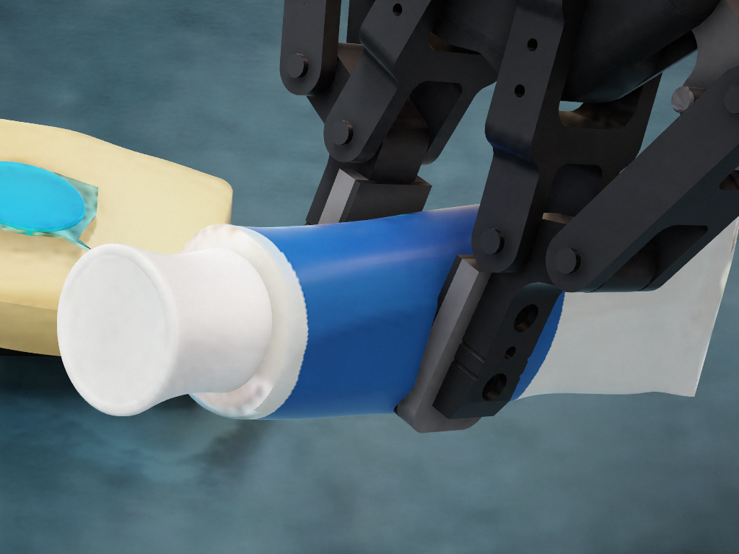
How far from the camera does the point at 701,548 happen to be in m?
0.610

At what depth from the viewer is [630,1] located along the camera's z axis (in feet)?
1.518

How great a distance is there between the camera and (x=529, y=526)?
0.615 m

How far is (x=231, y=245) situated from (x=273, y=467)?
0.564 ft

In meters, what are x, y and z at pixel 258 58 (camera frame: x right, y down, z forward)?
(-0.037, -0.073, 0.844)

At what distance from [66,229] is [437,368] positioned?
186 millimetres

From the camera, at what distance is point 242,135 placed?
2.602 feet

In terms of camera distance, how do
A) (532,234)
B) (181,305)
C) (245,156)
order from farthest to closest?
(245,156) > (532,234) > (181,305)

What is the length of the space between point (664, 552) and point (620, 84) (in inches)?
6.63

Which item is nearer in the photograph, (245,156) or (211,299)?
(211,299)

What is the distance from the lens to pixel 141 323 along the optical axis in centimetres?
44.8

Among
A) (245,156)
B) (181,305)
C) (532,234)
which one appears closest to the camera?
(181,305)

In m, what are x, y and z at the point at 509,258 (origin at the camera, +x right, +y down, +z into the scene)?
(0.027, -0.004, 0.481)

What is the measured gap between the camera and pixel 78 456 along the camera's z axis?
2.080 ft

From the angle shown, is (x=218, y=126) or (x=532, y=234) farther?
(x=218, y=126)

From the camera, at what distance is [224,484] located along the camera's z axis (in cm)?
62.6

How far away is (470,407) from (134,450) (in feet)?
0.527

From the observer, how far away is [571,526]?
616 mm

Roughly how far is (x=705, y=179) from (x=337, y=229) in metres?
0.076

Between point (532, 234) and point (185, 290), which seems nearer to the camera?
point (185, 290)

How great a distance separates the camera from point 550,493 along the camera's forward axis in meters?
0.628

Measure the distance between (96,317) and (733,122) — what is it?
12.0 centimetres

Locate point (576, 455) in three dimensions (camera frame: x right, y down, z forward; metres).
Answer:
(0.053, 0.046, 0.643)
